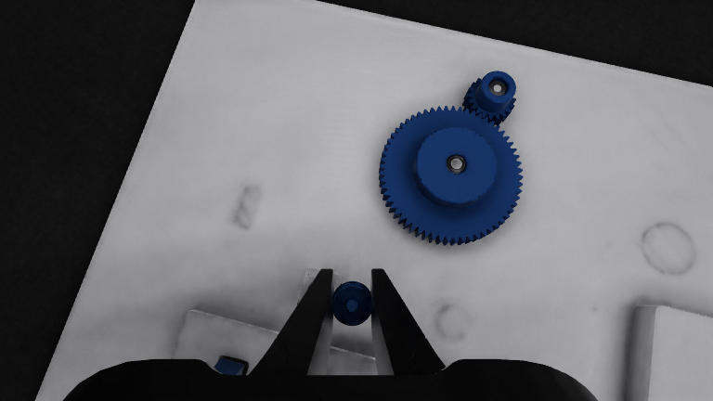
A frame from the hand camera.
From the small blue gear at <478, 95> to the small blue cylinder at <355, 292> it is 107mm.
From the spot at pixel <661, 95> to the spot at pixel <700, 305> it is 98mm.
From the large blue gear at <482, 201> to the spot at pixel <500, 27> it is 101mm.
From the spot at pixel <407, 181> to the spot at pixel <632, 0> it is 163mm.
